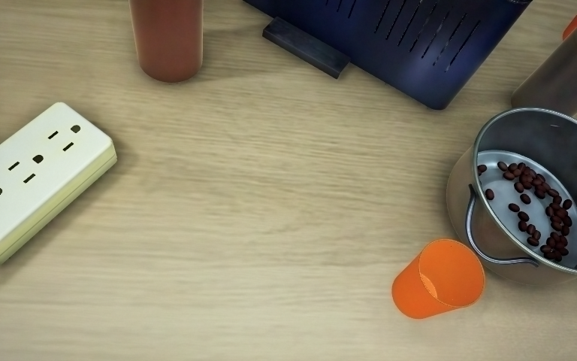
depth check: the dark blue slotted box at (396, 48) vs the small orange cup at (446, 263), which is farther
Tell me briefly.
The dark blue slotted box, it's more distant.

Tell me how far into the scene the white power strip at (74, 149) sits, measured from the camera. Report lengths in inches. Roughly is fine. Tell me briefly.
Approximately 11 inches.

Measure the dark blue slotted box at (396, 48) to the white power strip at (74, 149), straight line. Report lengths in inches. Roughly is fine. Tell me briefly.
I get 9 inches.

